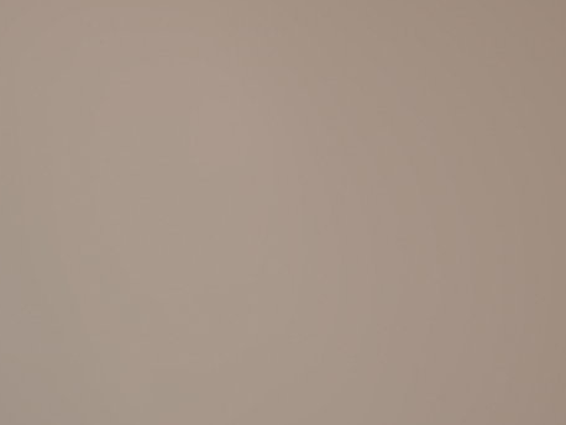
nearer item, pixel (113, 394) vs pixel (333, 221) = pixel (333, 221)
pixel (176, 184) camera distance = 5 ft
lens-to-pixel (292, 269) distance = 5 ft
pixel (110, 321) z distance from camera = 6 ft
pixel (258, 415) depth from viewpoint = 5 ft
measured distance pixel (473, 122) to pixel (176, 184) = 1 ft
